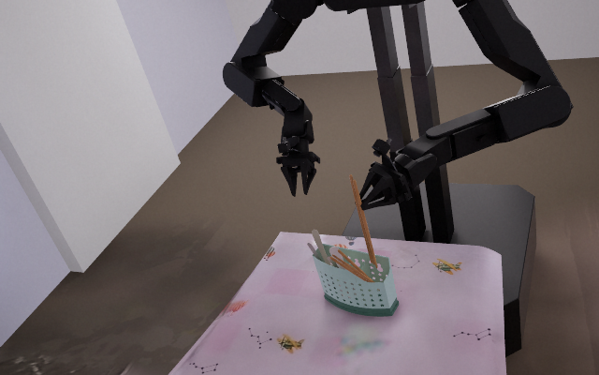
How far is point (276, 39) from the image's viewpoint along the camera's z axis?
5.483 ft

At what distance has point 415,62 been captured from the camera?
1672 mm

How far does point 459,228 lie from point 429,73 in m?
0.59

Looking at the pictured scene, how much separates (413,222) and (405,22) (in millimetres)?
664

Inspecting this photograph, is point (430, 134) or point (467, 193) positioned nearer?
point (430, 134)

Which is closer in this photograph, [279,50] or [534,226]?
[279,50]

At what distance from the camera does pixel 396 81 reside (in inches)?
68.88

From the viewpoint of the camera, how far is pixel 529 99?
53.83 inches

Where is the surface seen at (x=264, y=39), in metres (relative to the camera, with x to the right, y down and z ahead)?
(-0.094, -0.396, 1.682)

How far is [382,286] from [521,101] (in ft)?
1.68

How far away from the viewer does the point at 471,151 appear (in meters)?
1.41

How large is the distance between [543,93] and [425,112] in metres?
0.42

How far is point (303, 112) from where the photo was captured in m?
1.65

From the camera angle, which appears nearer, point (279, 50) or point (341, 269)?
point (341, 269)

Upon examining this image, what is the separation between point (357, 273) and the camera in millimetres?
1409

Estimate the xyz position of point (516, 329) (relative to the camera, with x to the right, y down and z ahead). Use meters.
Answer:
(0.625, 0.409, 1.808)

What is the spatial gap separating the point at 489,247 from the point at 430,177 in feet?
1.00

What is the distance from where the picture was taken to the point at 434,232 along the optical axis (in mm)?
1984

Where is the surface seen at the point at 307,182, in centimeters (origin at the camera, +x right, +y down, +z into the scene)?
(2.1, -1.3, 162.9)

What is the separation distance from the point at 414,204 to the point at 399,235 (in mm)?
178

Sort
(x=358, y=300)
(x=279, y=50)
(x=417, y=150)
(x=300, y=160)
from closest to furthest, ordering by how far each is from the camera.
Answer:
(x=417, y=150), (x=358, y=300), (x=300, y=160), (x=279, y=50)

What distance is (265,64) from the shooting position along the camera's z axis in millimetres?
1841

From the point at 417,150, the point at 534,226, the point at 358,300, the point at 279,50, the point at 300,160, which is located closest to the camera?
the point at 417,150
